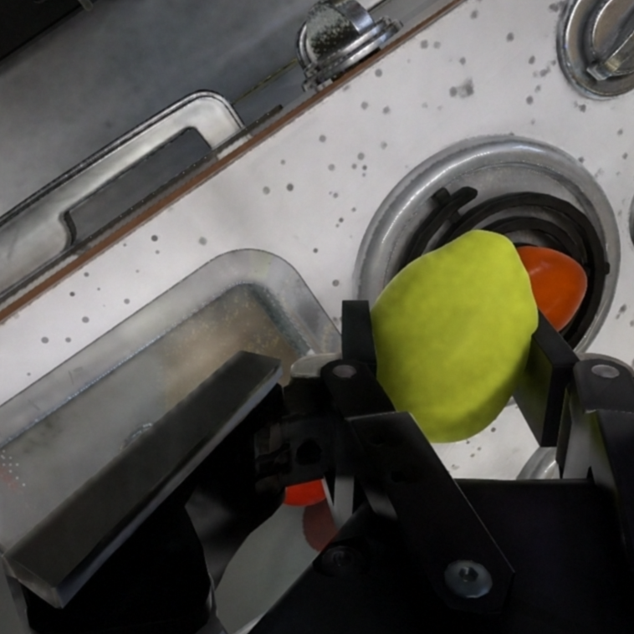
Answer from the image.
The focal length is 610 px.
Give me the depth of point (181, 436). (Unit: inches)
3.8

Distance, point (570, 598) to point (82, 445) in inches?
12.7

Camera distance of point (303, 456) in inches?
4.9

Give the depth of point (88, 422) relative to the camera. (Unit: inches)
13.6

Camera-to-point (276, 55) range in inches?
30.2

